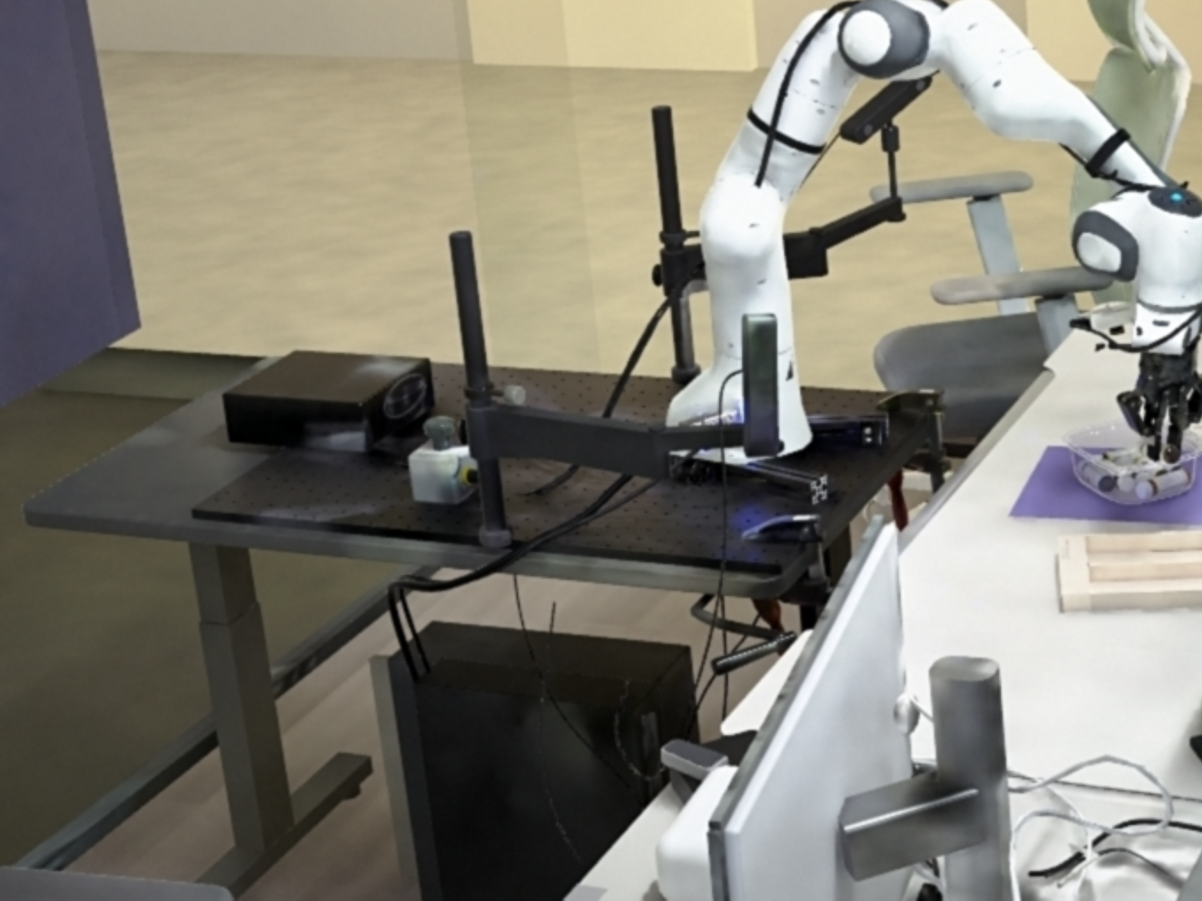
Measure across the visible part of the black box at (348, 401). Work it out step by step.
Actual span ~ 31.5 cm
Edge pixels: (222, 394), (431, 407)
Apparent span = sqrt((431 - 222)**2 + (407 - 394)**2) = 209 px
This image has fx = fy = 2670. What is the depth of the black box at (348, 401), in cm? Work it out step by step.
Depth = focal length * actual span / apparent span = 2670 * 31.5 / 209 = 402.4 cm
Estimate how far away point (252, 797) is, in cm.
426.3
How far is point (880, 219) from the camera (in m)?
4.115
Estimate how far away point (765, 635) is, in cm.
337.7
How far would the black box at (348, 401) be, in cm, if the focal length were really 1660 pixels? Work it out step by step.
Depth = focal length * actual span / apparent span = 1660 * 31.5 / 209 = 250.2 cm
